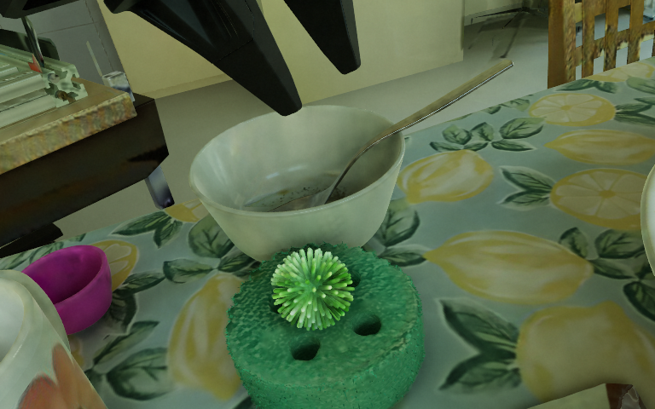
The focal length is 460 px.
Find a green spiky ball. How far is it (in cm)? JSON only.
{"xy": [301, 279], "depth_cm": 20.7}
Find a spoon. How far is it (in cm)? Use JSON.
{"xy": [491, 73], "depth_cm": 30.5}
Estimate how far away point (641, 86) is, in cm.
46.7
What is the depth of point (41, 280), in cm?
30.3
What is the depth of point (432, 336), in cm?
25.1
